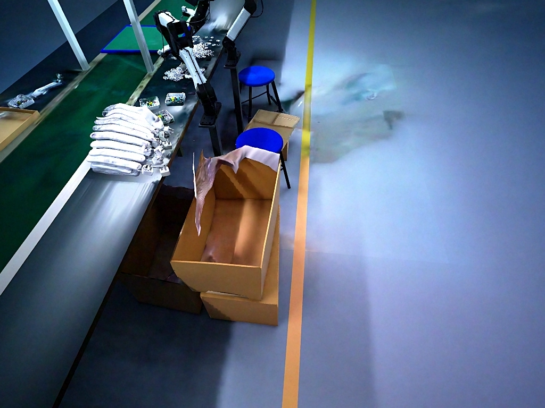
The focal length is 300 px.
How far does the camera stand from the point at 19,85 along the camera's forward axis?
1.806 metres

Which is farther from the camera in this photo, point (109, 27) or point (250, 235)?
point (109, 27)

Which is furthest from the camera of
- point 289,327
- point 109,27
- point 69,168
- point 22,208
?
point 109,27

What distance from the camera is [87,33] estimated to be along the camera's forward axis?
7.509ft

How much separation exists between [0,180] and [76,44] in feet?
3.269

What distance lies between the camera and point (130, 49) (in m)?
2.061

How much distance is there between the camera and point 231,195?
1.695m

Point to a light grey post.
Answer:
(132, 10)

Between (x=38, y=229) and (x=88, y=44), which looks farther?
(x=88, y=44)

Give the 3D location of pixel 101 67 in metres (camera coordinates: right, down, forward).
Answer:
(-1.097, -0.878, 1.944)

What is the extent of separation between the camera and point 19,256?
1061 mm

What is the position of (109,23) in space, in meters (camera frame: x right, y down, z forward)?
(-1.301, -1.446, 2.411)

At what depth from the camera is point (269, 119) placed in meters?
2.353

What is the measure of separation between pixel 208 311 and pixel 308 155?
142.9cm

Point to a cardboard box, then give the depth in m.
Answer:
[215,308], 1.484 m

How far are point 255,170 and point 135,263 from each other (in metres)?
0.809

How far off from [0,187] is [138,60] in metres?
1.166

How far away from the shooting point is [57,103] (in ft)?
5.489

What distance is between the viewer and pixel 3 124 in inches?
60.74
